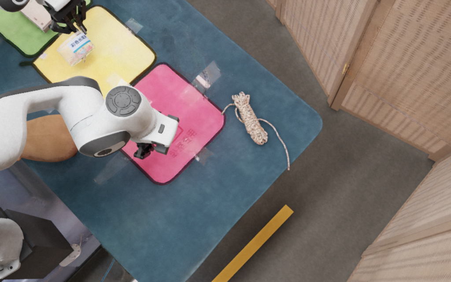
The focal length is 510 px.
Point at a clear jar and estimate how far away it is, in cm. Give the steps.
Position in the image: (71, 53)
Edge pixels: (63, 58), (88, 37)
Size in the image = √((88 - 63)² + (58 - 37)²) = 33 px
Physical size ≈ 9.3 cm
Distance from the camera = focal length · physical size / size in the image = 510 · 9.3 / 33 = 143.7 cm
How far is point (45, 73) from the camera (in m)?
1.56
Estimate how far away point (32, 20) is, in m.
1.58
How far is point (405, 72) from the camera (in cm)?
168.0
